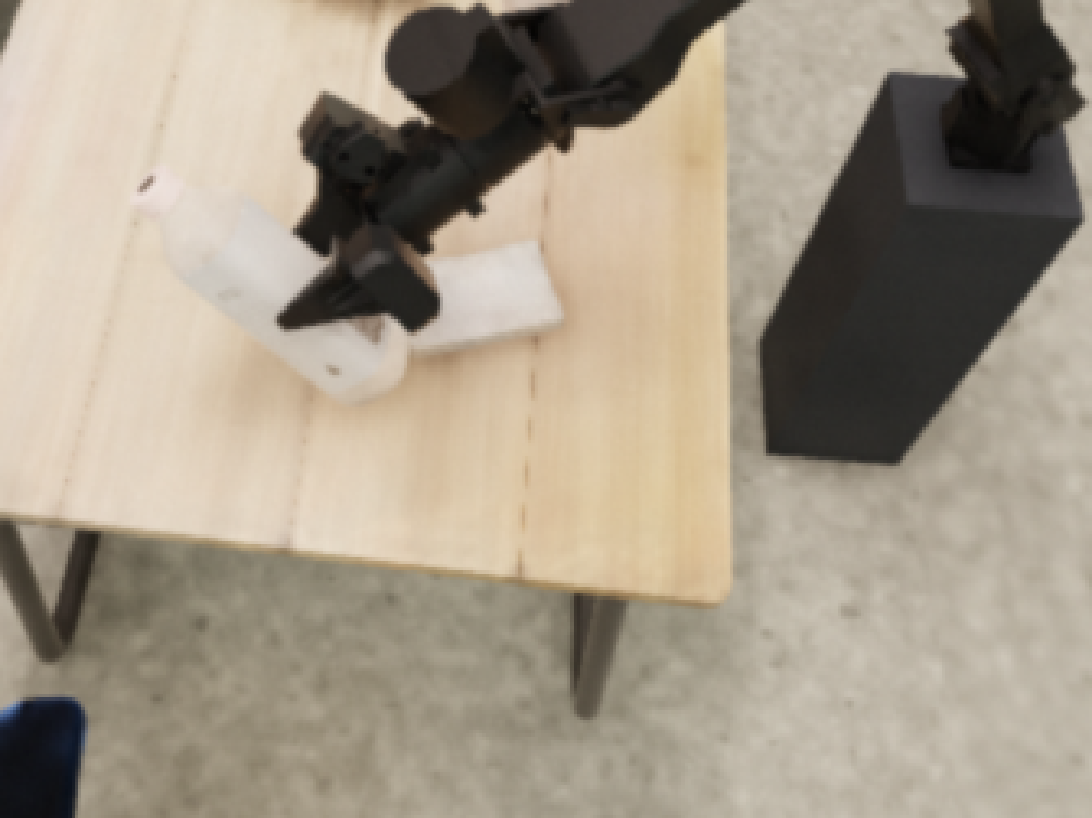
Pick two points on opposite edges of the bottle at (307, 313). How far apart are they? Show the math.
Physical size ≈ 18.9 cm
Edge pixels: (172, 205), (397, 385)
Size in the image = √((397 − 172)² + (385 − 205)²) = 288 px
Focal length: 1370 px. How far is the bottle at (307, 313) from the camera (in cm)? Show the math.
Depth = focal length × physical size / size in the image = 1370 × 18.9 / 288 = 89.9 cm
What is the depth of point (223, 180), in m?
1.06
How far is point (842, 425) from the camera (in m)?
1.39
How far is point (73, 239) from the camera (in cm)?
102.2
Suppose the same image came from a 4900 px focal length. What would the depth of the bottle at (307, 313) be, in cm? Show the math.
Depth = focal length × physical size / size in the image = 4900 × 18.9 / 288 = 321.6 cm
